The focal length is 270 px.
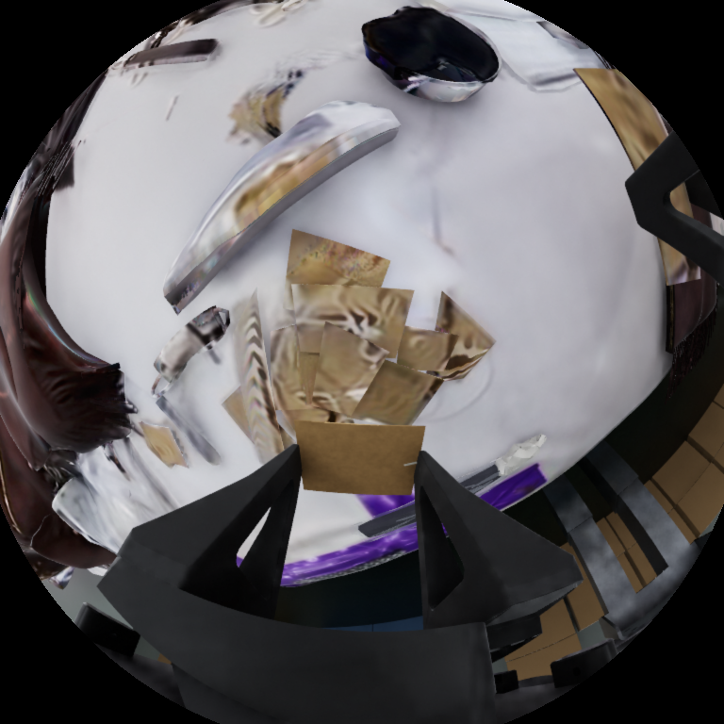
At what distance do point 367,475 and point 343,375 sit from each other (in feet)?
0.266

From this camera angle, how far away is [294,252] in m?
0.154

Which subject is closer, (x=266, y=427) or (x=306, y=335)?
(x=306, y=335)

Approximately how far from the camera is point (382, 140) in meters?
0.118

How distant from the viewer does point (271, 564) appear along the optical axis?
0.071m

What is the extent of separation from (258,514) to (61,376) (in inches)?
10.30

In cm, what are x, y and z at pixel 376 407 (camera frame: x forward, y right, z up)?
(18.7, 1.0, -3.2)

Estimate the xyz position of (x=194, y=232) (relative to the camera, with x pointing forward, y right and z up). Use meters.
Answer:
(0.132, -0.105, 0.082)

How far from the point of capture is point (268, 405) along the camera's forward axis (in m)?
0.189

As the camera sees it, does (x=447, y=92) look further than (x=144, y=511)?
No

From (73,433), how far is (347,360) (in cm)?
32.0

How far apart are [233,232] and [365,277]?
0.271ft

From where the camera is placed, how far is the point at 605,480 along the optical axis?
258mm

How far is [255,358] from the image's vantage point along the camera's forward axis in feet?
0.578

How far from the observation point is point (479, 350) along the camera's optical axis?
173mm

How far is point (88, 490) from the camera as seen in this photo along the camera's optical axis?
0.726 feet

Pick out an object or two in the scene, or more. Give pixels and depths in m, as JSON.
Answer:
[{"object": "brown card", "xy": [340, 392], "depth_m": 0.182}, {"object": "round bowl", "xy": [430, 84], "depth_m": 0.092}, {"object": "brown paper tag", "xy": [349, 454], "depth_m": 0.104}]

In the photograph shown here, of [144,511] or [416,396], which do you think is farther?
[144,511]
